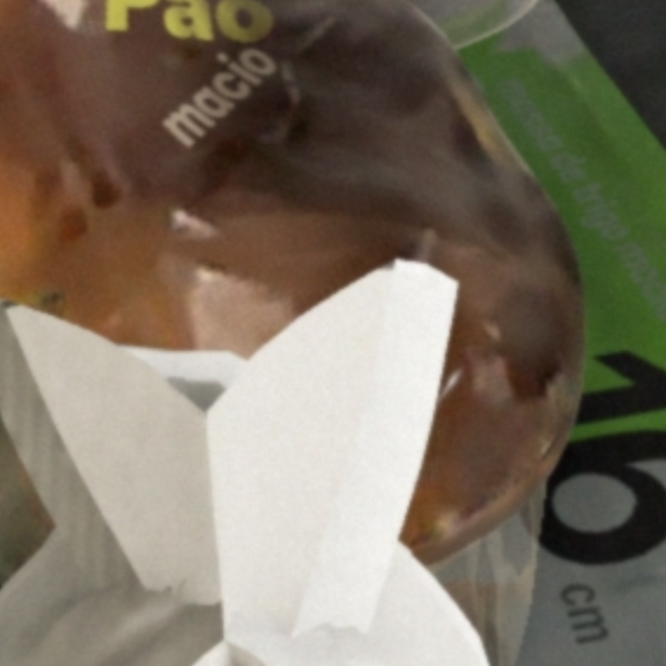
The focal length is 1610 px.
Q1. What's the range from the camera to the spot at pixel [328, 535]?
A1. It's 8.2 centimeters away.

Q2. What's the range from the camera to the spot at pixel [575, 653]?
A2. It's 33.0 centimeters away.

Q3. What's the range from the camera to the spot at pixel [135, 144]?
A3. It's 32.1 centimeters away.

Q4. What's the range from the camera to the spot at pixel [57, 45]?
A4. It's 32.9 centimeters away.

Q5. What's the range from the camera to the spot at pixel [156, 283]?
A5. It's 30.2 centimeters away.

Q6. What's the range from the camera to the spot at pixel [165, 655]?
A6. It's 7.7 centimeters away.

